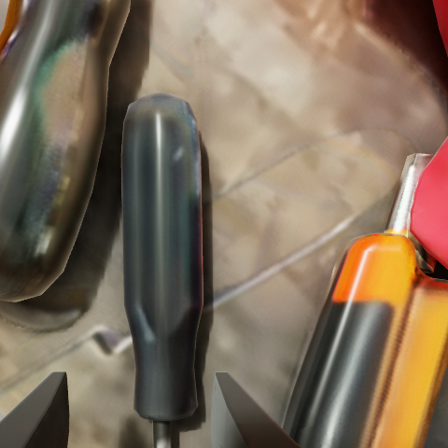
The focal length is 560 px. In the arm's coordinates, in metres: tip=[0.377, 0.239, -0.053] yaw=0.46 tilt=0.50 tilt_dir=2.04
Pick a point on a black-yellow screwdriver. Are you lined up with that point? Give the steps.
Black-yellow screwdriver: at (50, 152)
Where the gripper would land: (142, 372)
Offset right in the picture: about -0.021 m
Offset up in the picture: about 0.050 m
Picture right, in the arm's axes = (cos(yaw), sin(yaw)) = (cos(0.46), sin(0.46)) = (0.896, 0.444)
Picture up, in the arm's axes = (-sin(yaw), cos(yaw)) = (-0.444, 0.896)
Move = offset right * picture right + offset up * picture up = -0.021 * (0.896, 0.444) + 0.050 * (-0.444, 0.896) = (-0.041, 0.035) m
Target = tip + move = (0.377, 0.239) + (-0.041, 0.035) = (0.336, 0.274) m
Distance to move = sqrt((-0.041)^2 + 0.035^2) = 0.054 m
Lined up (within 0.02 m)? 0.054 >= 0.02, so no
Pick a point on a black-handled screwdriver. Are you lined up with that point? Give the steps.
Black-handled screwdriver: at (169, 245)
Where the gripper would land: (142, 372)
Offset right in the picture: about 0.006 m
Offset up in the picture: about 0.030 m
Picture right, in the arm's axes = (cos(yaw), sin(yaw)) = (cos(0.46), sin(0.46)) = (0.896, 0.444)
Picture up, in the arm's axes = (-sin(yaw), cos(yaw)) = (-0.444, 0.896)
Move = offset right * picture right + offset up * picture up = 0.006 * (0.896, 0.444) + 0.030 * (-0.444, 0.896) = (-0.008, 0.030) m
Target = tip + move = (0.377, 0.239) + (-0.008, 0.030) = (0.369, 0.269) m
Distance to move = sqrt((-0.008)^2 + 0.030^2) = 0.031 m
Lined up (within 0.02 m)? 0.031 >= 0.02, so no
